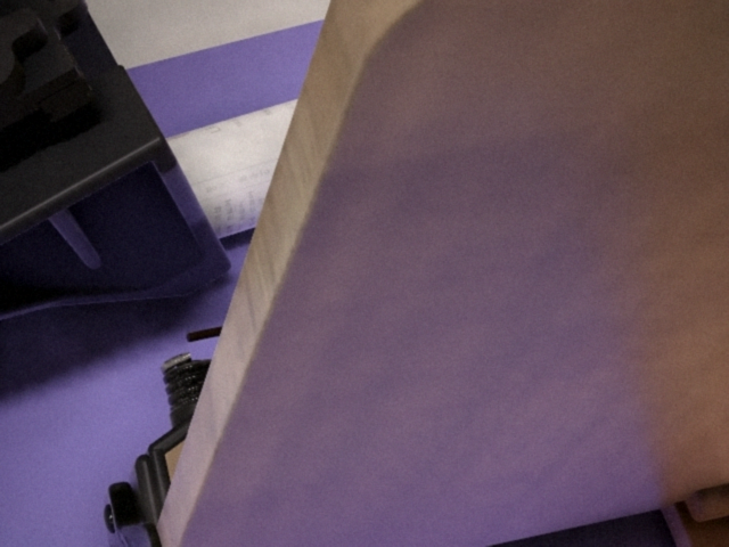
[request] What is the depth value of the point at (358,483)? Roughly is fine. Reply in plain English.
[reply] Close to 34 centimeters.
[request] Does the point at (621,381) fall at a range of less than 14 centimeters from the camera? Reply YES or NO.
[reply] NO
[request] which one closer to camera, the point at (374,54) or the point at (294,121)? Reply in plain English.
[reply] The point at (374,54) is closest.
